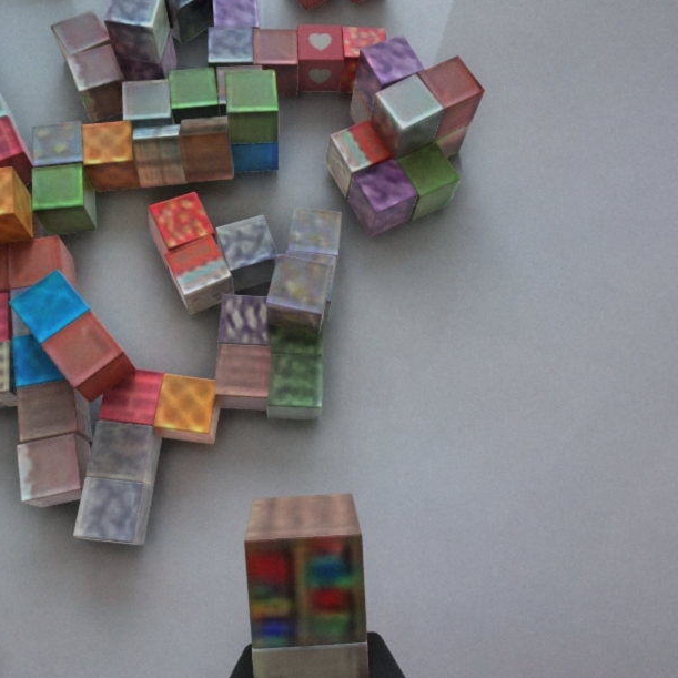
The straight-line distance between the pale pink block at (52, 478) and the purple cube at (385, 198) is 0.17 m.
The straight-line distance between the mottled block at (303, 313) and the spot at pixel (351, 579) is 0.13 m.
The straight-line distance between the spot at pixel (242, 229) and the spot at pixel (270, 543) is 0.17 m.
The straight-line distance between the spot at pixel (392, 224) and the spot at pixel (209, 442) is 0.12 m.
